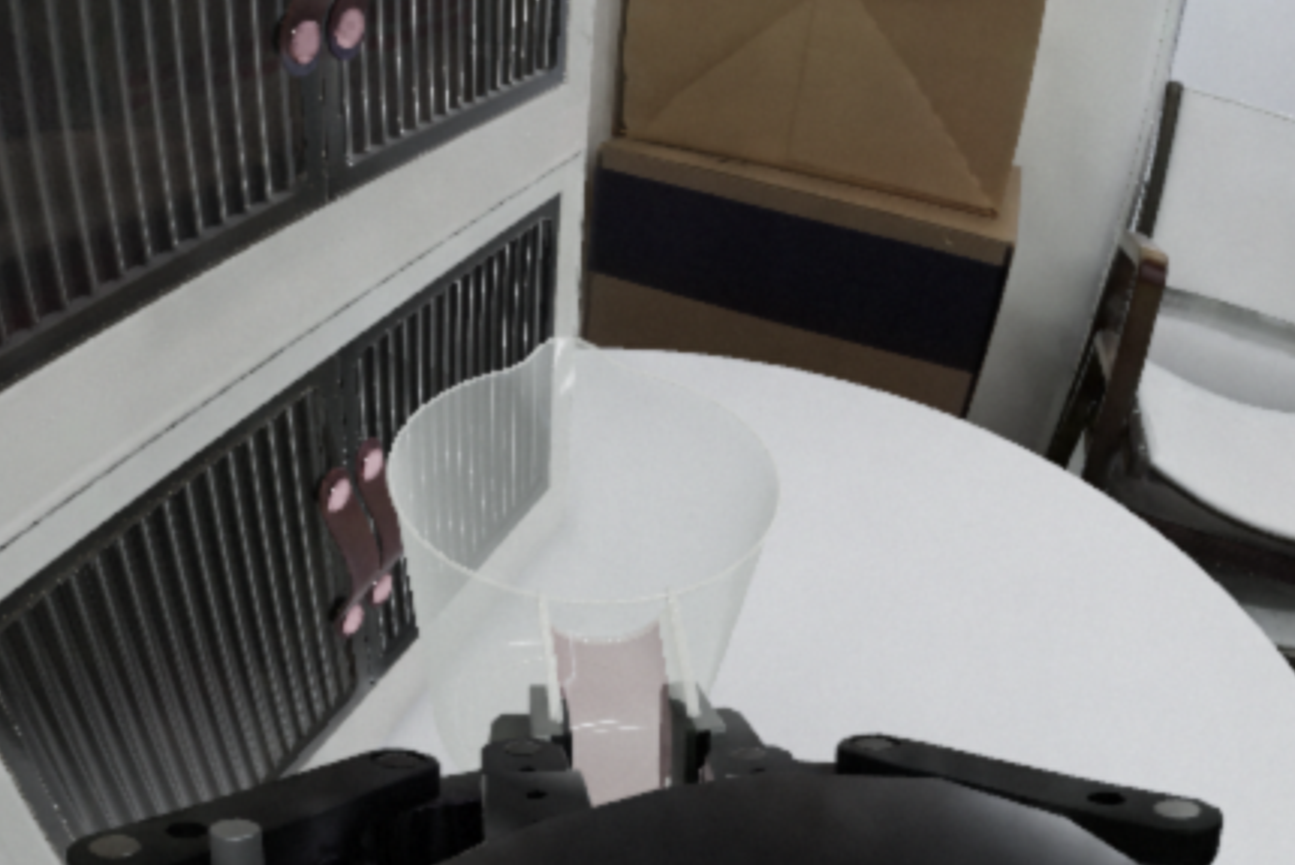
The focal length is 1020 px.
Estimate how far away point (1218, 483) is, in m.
1.048
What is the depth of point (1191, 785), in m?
0.491
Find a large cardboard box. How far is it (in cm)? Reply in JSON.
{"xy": [766, 28], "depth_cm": 123.1}
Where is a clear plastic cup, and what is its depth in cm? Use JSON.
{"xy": [567, 541], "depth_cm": 26.7}
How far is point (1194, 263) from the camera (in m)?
1.319
